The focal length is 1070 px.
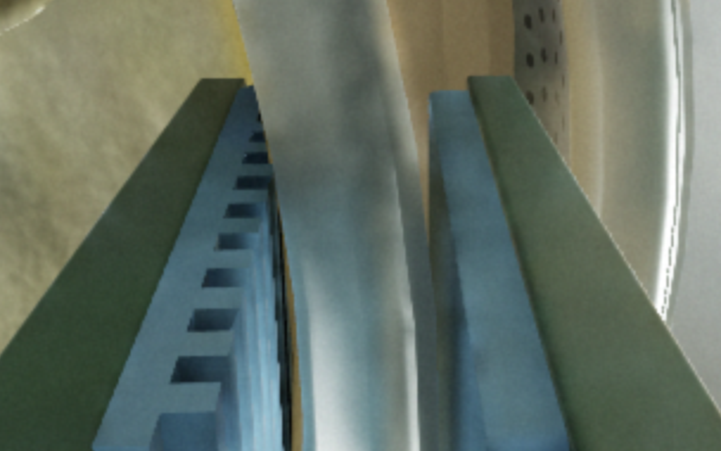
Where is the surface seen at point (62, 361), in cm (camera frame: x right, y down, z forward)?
(-1.2, 0.5, 4.4)

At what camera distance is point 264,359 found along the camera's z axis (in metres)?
0.058

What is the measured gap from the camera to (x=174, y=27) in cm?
12.7

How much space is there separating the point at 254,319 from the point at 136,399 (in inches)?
0.50

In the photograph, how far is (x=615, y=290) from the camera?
0.158 feet

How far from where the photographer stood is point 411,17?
0.267ft

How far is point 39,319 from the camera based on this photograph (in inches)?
1.86

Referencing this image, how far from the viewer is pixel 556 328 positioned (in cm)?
4.5

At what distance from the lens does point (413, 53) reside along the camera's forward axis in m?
0.082

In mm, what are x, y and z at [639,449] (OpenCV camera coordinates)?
(10, 8, 37)

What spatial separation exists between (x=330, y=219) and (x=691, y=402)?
0.022 metres

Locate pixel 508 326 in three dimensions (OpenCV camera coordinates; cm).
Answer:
(0.7, 0.4, 4.7)

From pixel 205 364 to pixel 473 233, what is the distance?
0.018 metres

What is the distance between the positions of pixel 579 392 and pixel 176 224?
0.025 m

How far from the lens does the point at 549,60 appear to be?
0.115 metres

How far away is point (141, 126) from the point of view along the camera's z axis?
0.451 feet
